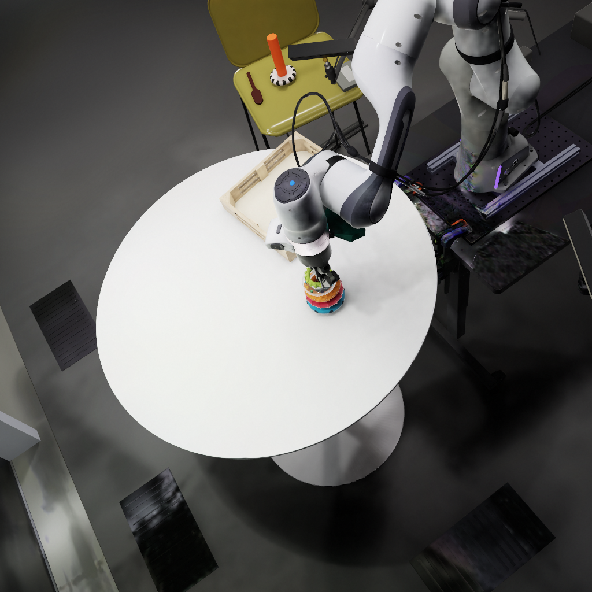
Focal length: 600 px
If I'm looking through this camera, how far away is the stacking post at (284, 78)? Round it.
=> 236 cm.
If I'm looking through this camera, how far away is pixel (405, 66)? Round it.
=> 105 cm.
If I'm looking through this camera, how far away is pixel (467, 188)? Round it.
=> 163 cm.
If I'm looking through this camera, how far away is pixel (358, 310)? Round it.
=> 147 cm.
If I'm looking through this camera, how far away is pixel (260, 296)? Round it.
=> 156 cm.
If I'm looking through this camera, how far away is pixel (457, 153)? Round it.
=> 169 cm.
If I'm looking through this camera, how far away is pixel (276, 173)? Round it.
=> 174 cm.
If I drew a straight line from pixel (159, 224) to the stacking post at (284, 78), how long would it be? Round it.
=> 95 cm.
